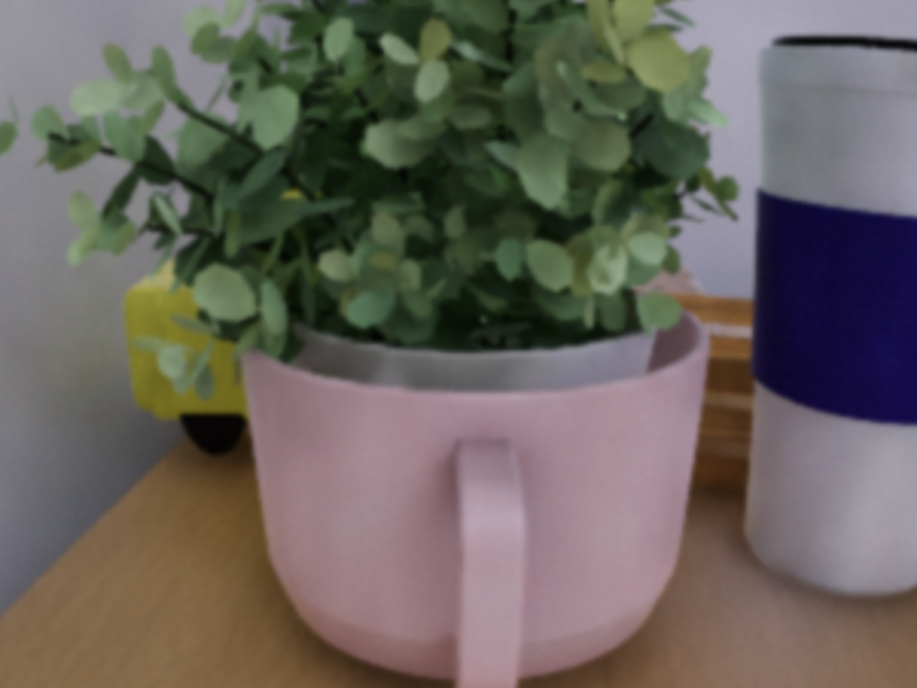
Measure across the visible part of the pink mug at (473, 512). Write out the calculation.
Physical size ≈ 10.6 cm
Opposite edges: (265, 529), (688, 496)
Size in the image = sqrt((688 - 265)^2 + (529 - 496)^2) = 424 px
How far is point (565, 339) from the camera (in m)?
0.216
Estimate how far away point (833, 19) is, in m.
0.580
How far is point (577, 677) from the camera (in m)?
0.231
